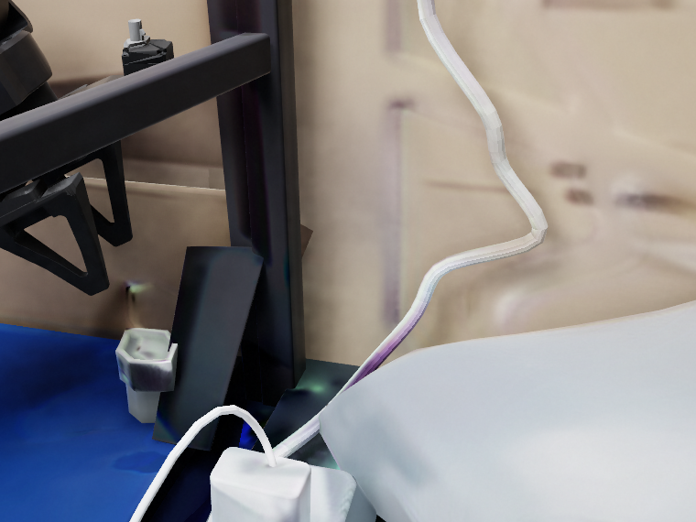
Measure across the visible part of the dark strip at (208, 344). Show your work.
Real size ≈ 4.7 cm
Endpoints: (170, 338), (238, 350)
Size in the image = sqrt((238 - 170)^2 + (350 - 338)^2) = 69 px
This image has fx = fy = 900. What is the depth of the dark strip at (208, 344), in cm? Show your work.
Distance from the camera = focal length * real size / size in the image = 900 * 4.7 / 69 = 61.3 cm
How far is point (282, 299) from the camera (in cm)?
60.2
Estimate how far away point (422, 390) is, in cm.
51.3
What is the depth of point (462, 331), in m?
0.61
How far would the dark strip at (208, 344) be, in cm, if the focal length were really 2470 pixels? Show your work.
Distance from the camera = focal length * real size / size in the image = 2470 * 4.7 / 69 = 168.2 cm
